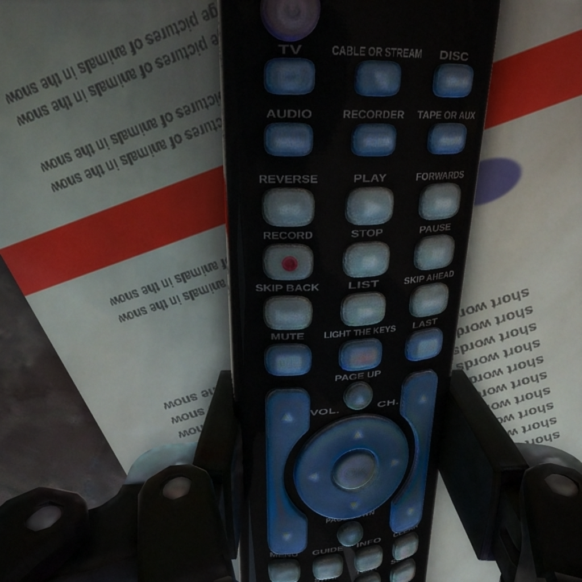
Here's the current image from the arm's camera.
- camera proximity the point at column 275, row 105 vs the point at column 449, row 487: The point at column 275, row 105
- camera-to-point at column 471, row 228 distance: 0.119 meters
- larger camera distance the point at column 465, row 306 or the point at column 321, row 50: The point at column 465, row 306
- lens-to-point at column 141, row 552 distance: 0.065 meters
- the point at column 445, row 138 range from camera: 0.084 meters
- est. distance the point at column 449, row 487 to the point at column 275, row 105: 0.087 meters
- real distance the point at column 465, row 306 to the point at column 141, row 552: 0.095 meters
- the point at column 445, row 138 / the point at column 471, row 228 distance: 0.041 meters
